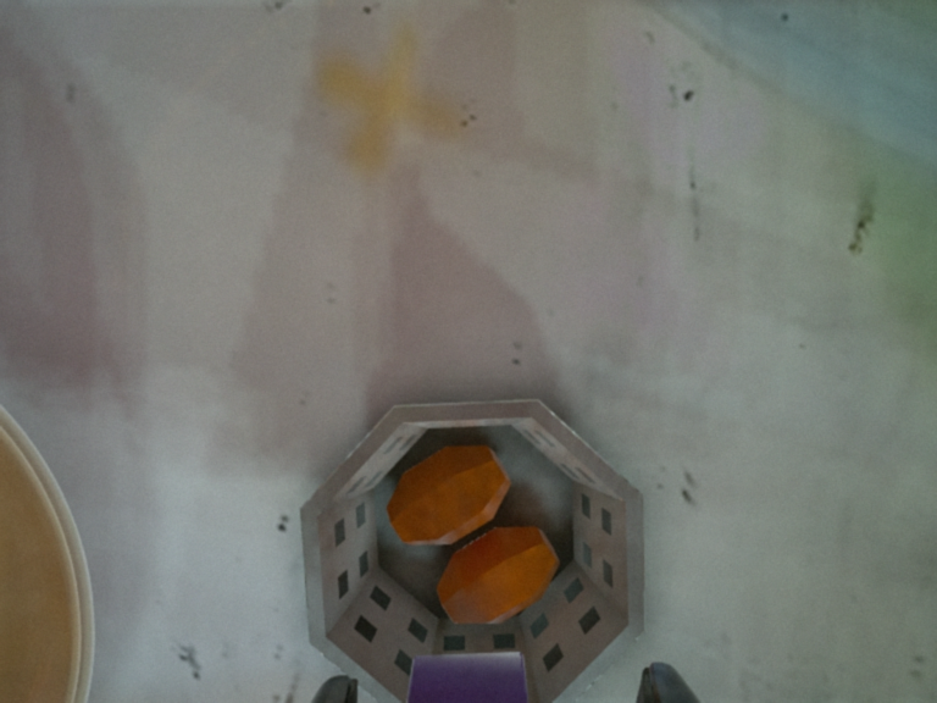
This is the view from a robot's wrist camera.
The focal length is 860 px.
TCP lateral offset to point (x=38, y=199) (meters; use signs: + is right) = -0.07
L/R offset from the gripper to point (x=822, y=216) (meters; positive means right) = +0.05
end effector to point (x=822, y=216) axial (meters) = 0.07
